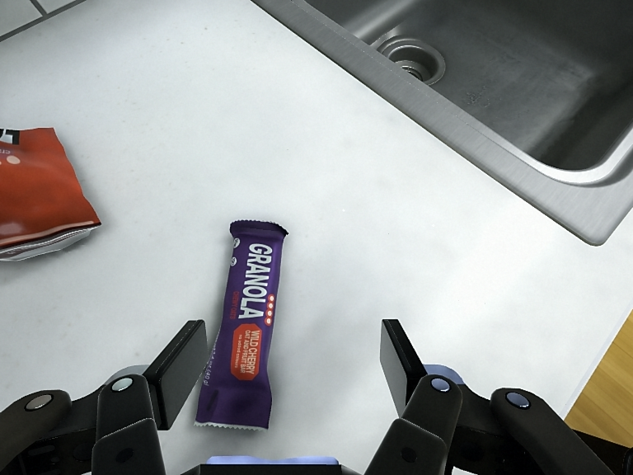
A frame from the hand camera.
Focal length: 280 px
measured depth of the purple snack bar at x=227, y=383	18.9 cm
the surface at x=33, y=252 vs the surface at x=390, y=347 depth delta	10.0 cm
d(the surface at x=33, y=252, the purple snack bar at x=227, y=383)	17.6 cm
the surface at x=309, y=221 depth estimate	24.4 cm
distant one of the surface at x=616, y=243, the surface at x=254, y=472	the surface at x=616, y=243
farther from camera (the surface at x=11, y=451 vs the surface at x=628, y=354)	the surface at x=628, y=354
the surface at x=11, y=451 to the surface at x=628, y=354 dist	155.7 cm
